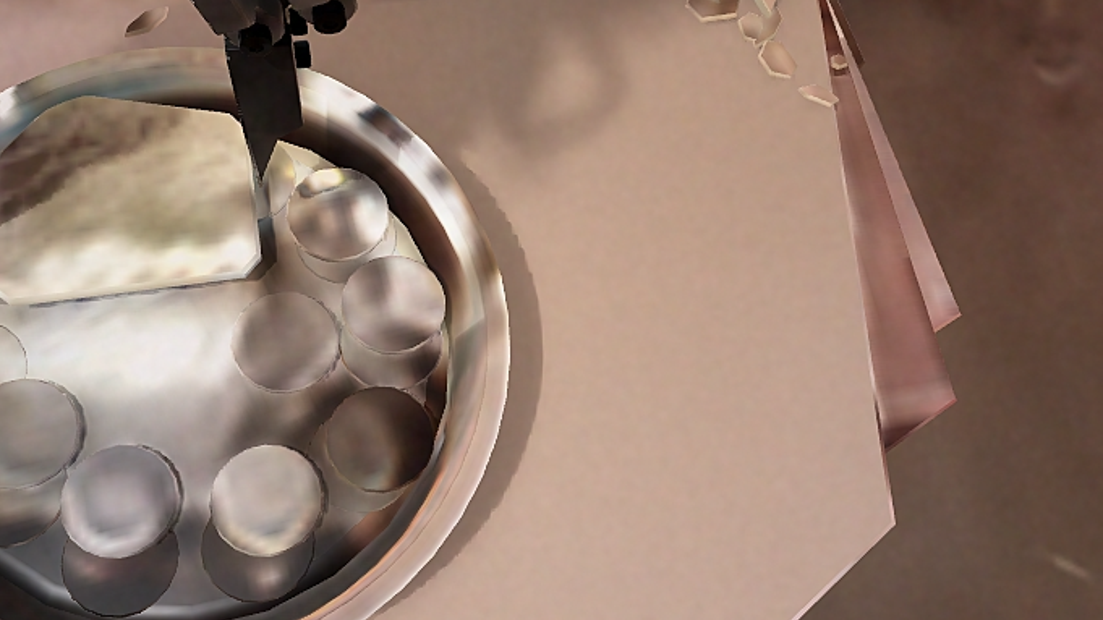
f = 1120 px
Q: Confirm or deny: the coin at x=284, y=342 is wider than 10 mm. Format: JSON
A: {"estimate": true}
